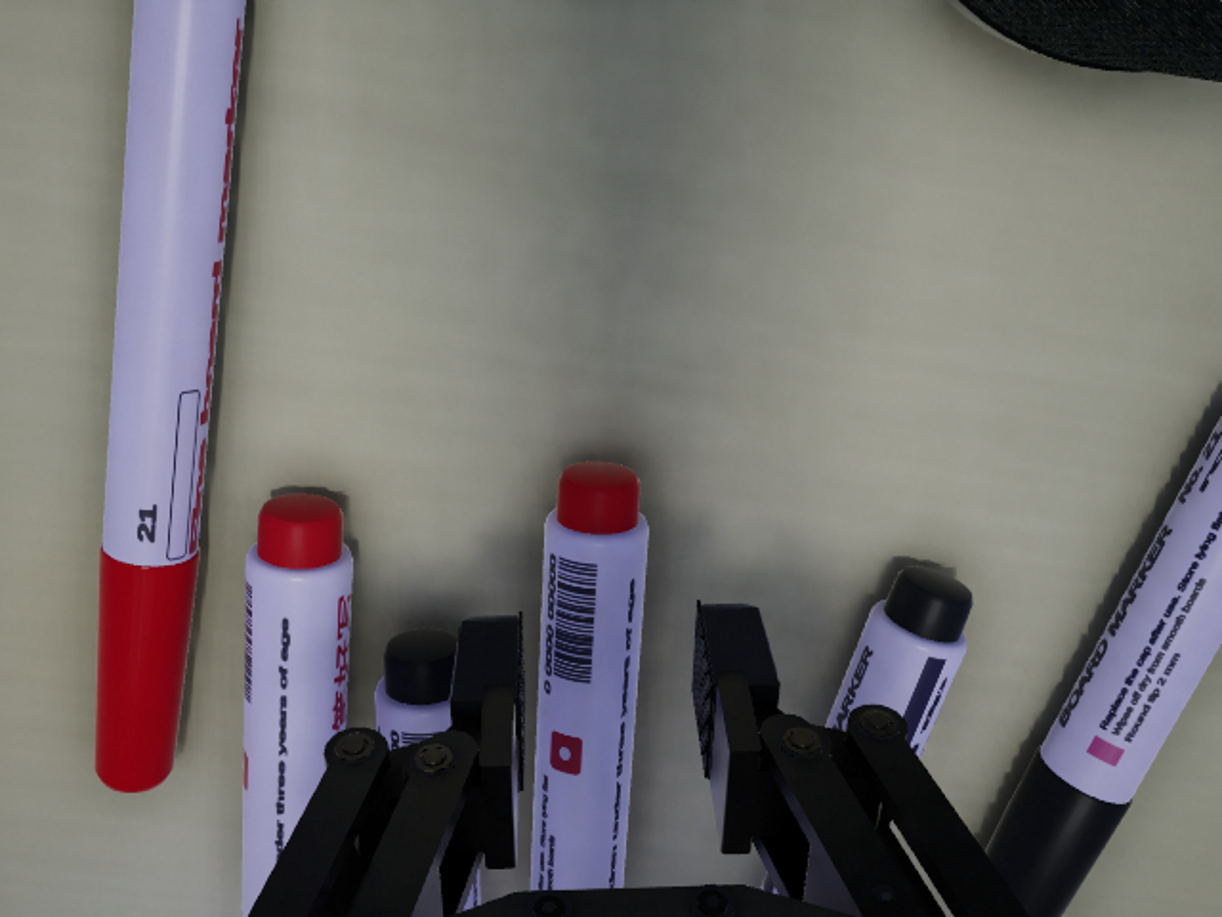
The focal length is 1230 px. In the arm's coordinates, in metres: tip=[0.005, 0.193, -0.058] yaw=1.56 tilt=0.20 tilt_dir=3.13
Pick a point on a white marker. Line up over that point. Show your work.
White marker: at (583, 725)
Going straight down, the gripper lands at: (604, 585)
Error right in the picture ≈ -0.005 m
Error up in the picture ≈ -0.025 m
Picture right, in the arm's axes = (cos(yaw), sin(yaw)) = (cos(1.56), sin(1.56)) = (0.011, 1.000)
Picture up, in the arm's axes = (-sin(yaw), cos(yaw)) = (-1.000, 0.011)
Move = error right × picture right + error up × picture up = -0.005 × (0.011, 1.000) + (-0.025) × (-1.000, 0.011) = (0.025, -0.005) m
Goal = tip + move = (0.005, 0.193) + (0.025, -0.005) = (0.030, 0.188) m
Length of the move = √(0.025² + (-0.005)²) = 0.025 m
Lined up before the move (within 0.02 m)? 0.025 ≥ 0.02, so no
